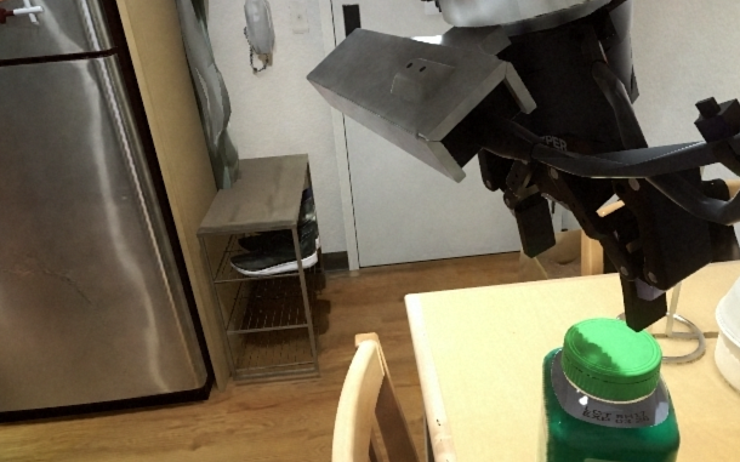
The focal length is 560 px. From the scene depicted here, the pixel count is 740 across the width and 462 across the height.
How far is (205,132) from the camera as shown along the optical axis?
80.22 inches

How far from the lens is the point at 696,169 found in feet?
0.731

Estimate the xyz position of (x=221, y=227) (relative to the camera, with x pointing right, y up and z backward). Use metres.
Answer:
(-0.477, 0.012, -1.819)

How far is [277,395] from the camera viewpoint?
1975 millimetres

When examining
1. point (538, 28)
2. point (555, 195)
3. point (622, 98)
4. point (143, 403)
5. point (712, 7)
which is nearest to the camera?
point (622, 98)

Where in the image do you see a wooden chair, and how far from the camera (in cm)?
(364,391), 71.5 cm

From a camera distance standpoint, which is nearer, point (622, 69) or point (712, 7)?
point (622, 69)

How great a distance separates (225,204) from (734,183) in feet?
5.027

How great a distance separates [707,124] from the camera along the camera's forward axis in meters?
0.104

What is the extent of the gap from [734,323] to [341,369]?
59.16 inches

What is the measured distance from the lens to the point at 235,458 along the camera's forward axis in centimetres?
174.3

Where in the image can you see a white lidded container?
(730,355)

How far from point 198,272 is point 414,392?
0.829 metres

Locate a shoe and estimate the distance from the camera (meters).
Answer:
(271, 258), 1.882 meters

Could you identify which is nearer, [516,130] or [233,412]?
[516,130]

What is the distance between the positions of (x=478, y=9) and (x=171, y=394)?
1.951 meters

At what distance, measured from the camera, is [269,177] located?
2200mm

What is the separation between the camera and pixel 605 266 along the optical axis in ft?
3.927

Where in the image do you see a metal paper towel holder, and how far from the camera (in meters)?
(699, 336), 0.864 meters

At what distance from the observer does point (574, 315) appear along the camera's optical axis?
0.954 metres

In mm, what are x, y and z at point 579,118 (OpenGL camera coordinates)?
(90, 49, -237)
